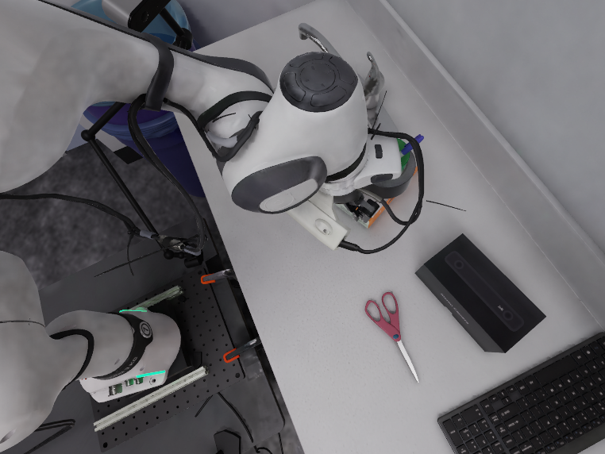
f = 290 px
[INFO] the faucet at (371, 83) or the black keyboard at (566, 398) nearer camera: black keyboard
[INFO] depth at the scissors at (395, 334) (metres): 0.558
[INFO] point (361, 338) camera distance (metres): 0.573
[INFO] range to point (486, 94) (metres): 0.594
